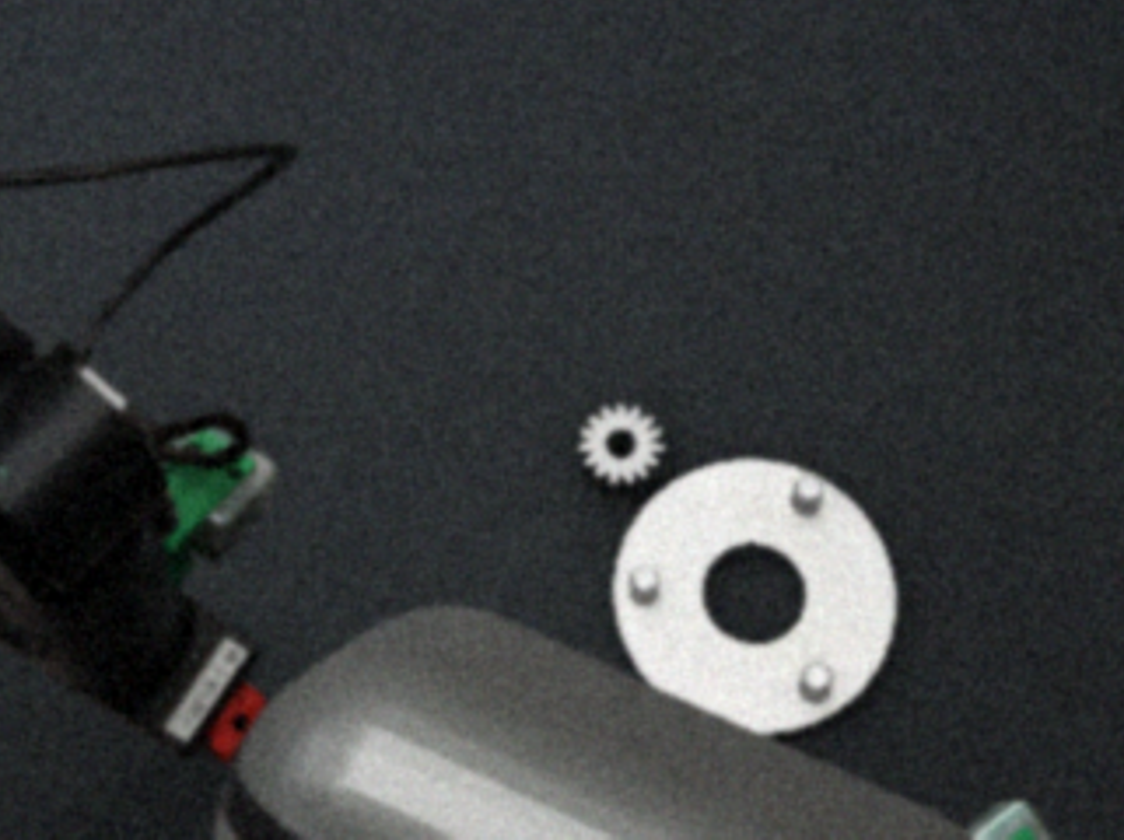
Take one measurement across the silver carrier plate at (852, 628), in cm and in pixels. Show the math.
Real size ≈ 13.7 cm
Opposite edges: (627, 532), (885, 649)
Apparent size = √((885 − 627)² + (649 − 532)²) = 283 px
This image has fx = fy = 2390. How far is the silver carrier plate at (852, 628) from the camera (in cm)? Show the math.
Depth = focal length × real size / apparent size = 2390 × 13.7 / 283 = 115.7 cm
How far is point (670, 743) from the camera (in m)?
0.542
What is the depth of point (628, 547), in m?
1.191
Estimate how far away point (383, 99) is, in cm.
131.0
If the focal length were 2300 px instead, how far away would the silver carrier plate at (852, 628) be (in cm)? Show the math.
Depth = focal length × real size / apparent size = 2300 × 13.7 / 283 = 111.3 cm
